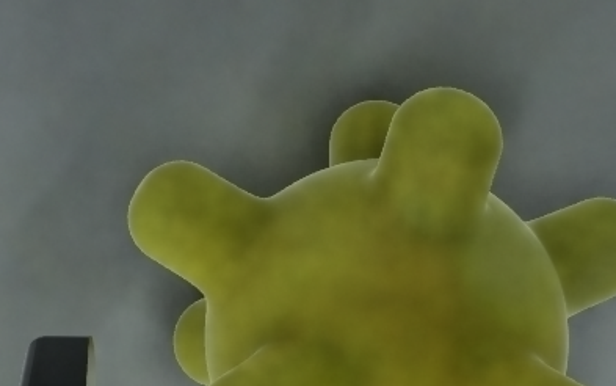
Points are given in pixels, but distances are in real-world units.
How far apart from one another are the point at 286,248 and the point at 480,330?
26 millimetres

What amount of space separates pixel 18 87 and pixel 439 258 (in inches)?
2.98

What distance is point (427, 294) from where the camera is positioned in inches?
6.87

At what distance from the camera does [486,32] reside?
222 mm

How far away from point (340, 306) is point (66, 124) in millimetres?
64

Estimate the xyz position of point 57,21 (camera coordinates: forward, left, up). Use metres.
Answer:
(0.214, 0.038, 0.026)

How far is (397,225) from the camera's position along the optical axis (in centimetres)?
17.8

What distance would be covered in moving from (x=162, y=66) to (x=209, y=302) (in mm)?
44

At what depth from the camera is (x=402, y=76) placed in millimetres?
222

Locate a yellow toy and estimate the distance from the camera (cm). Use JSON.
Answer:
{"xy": [312, 361], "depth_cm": 17.1}

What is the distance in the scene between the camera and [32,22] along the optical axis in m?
0.214

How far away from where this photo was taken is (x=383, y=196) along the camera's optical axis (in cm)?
17.9

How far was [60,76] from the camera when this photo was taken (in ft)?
0.709

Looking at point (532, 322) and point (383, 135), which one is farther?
point (383, 135)

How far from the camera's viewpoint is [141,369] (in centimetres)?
22.8

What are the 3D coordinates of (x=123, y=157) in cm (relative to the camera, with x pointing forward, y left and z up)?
(22.0, 2.9, 0.5)
